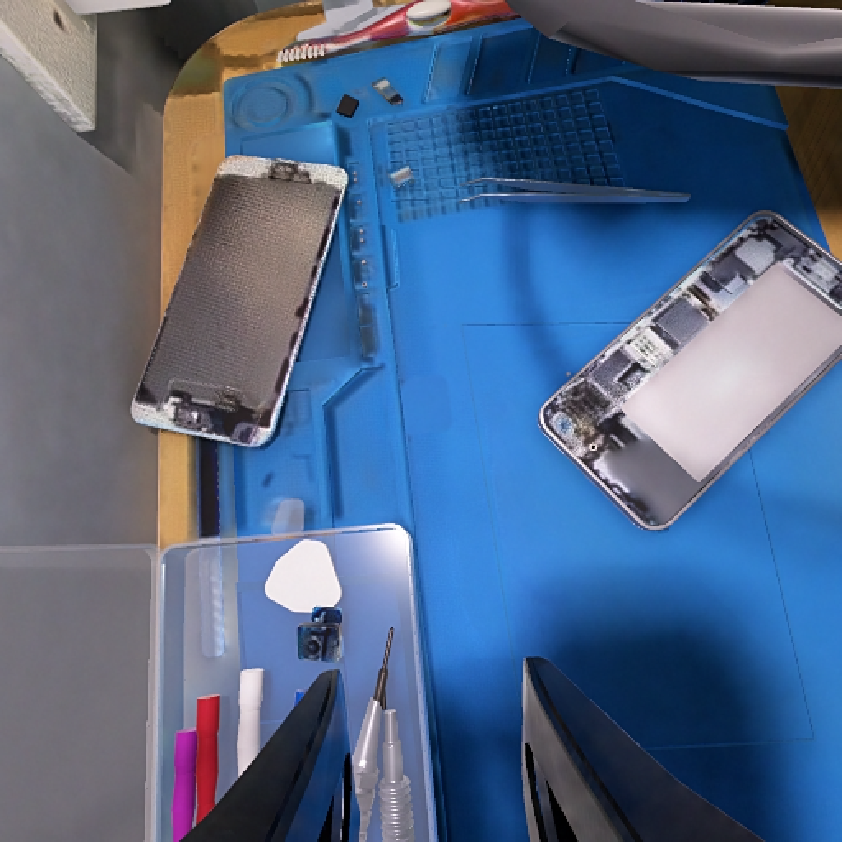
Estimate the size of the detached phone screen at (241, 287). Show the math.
Real size ≈ 15.1 cm
Edge pixels: (197, 437), (280, 158)
Size in the image = √((280 − 197)² + (437 − 158)²) = 291 px
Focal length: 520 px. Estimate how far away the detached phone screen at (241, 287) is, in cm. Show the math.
Distance from the camera = focal length × real size / size in the image = 520 × 15.1 / 291 = 27.0 cm
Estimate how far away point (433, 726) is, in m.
0.208
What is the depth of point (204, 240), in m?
0.267
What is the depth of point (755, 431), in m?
0.223
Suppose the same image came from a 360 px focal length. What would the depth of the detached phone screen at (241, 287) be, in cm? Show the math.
Distance from the camera = focal length × real size / size in the image = 360 × 15.1 / 291 = 18.7 cm
